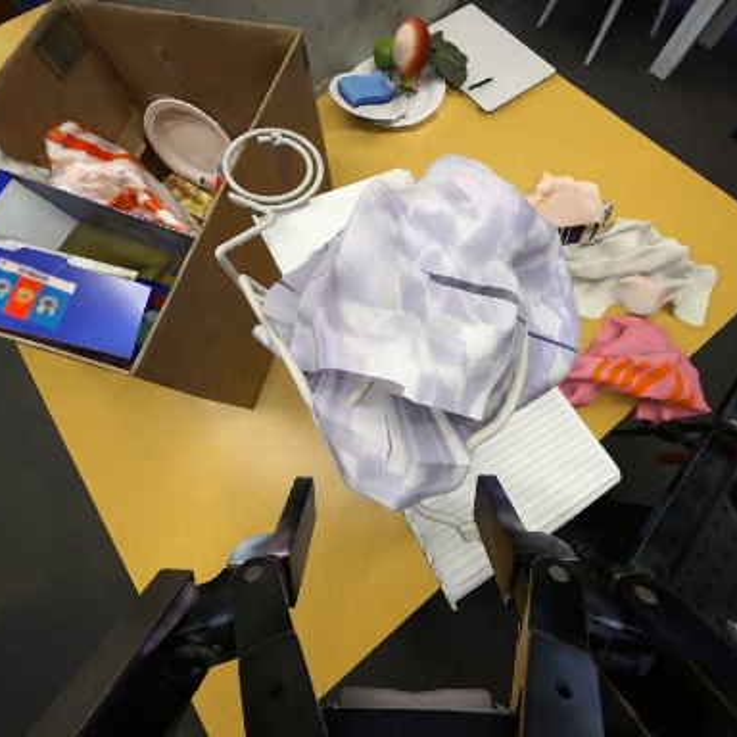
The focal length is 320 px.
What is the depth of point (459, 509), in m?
0.23
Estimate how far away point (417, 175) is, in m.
0.66
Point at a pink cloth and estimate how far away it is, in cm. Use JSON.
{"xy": [626, 344], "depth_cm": 50.3}
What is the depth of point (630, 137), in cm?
66.3
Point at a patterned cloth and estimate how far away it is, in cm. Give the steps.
Position in the image: (419, 265)
Endpoints: (319, 433), (535, 210)
Span in the image = sqrt((535 - 319)**2 + (433 - 210)**2) = 310 px
Real span ~ 15.1 cm
Depth = focal length * real span / span in the image = 320 * 15.1 / 310 = 15.6 cm
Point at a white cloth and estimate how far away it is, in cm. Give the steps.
Position in the image: (613, 254)
Endpoints: (635, 314), (642, 221)
Span in the image = sqrt((642 - 635)**2 + (314 - 221)**2) = 93 px
Real span ~ 15.6 cm
Depth = focal length * real span / span in the image = 320 * 15.6 / 93 = 53.7 cm
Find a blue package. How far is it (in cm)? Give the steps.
Position in the image: (98, 292)
Endpoints: (25, 333), (45, 248)
Span in the image = sqrt((45 - 25)**2 + (333 - 248)**2) = 87 px
Real span ~ 9.1 cm
Depth = focal length * real span / span in the image = 320 * 9.1 / 87 = 33.5 cm
